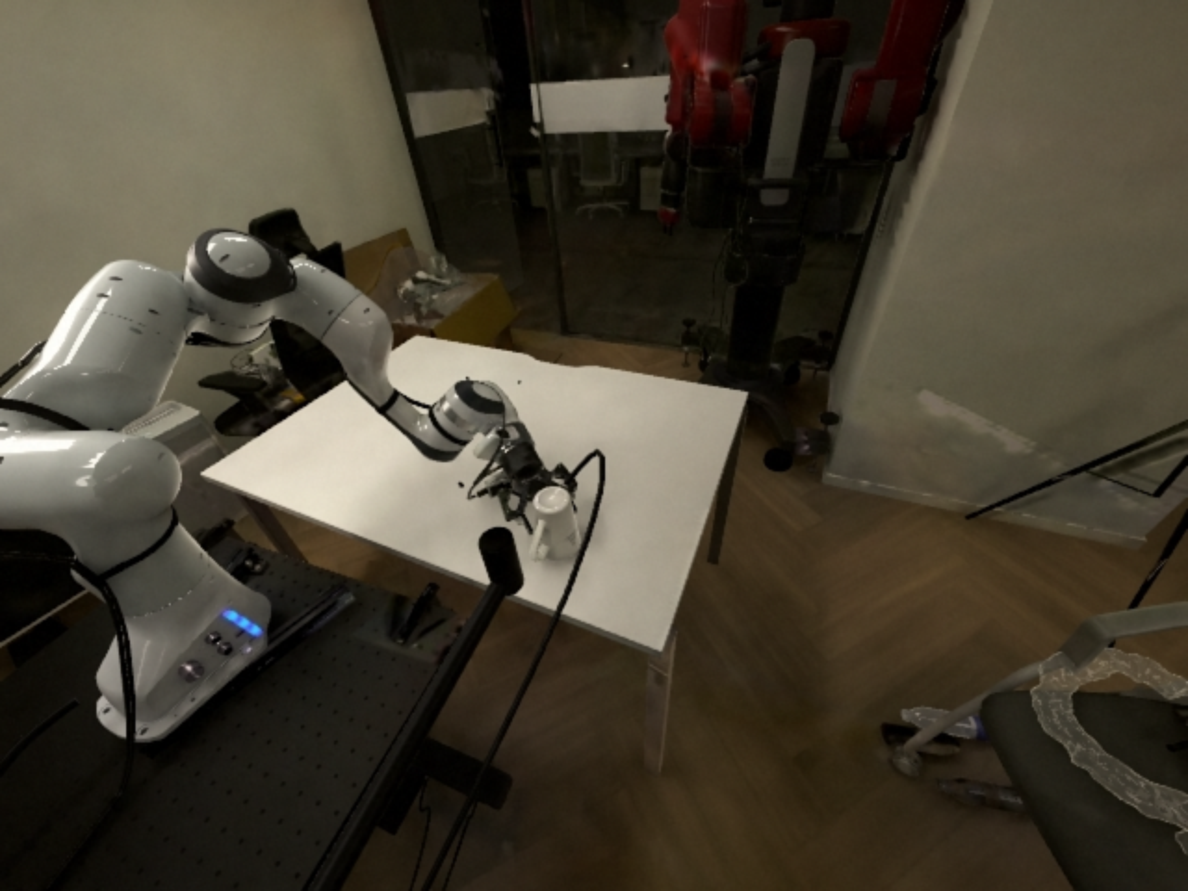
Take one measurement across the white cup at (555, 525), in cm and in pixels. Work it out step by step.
Physical span ≈ 14.4 cm
Edge pixels: (555, 486), (555, 560)
Span in the image = 560 - 486 = 74 px
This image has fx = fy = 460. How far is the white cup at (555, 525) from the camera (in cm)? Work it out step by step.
Depth = focal length × physical span / span in the image = 460 × 14.4 / 74 = 89.5 cm
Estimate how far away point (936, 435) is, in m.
1.676
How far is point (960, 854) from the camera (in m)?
1.058
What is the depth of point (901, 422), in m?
1.699
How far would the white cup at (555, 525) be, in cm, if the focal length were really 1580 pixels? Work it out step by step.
Depth = focal length × physical span / span in the image = 1580 × 14.4 / 74 = 307.5 cm
